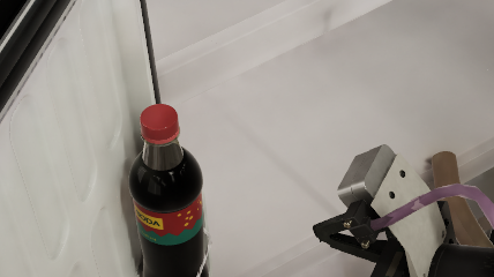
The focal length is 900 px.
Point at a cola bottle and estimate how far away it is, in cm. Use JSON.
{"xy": [177, 172], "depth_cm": 74.2}
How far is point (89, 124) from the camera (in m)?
0.69
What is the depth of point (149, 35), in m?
0.77
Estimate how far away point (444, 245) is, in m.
0.58
